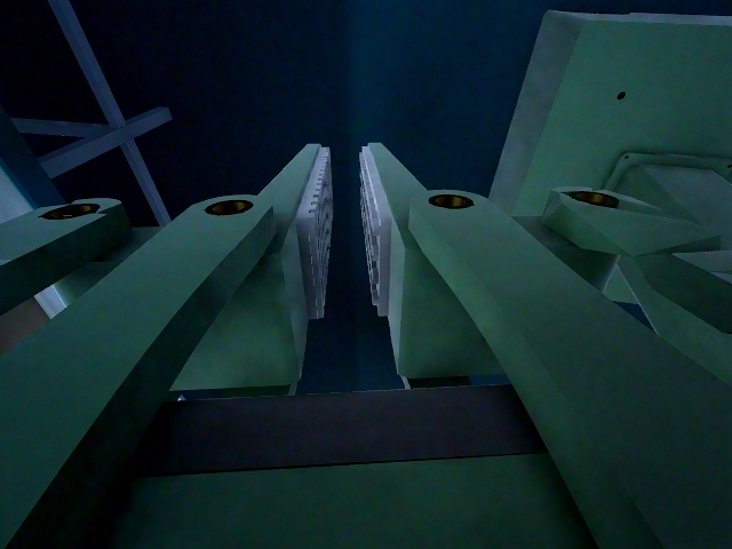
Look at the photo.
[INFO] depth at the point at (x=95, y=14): 89.6 cm
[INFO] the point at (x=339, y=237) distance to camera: 124.7 cm
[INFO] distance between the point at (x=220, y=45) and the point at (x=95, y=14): 35.8 cm
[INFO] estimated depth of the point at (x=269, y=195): 6.2 cm
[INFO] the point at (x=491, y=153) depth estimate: 94.3 cm
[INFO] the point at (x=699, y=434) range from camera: 1.5 cm
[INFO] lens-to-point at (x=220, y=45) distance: 88.9 cm
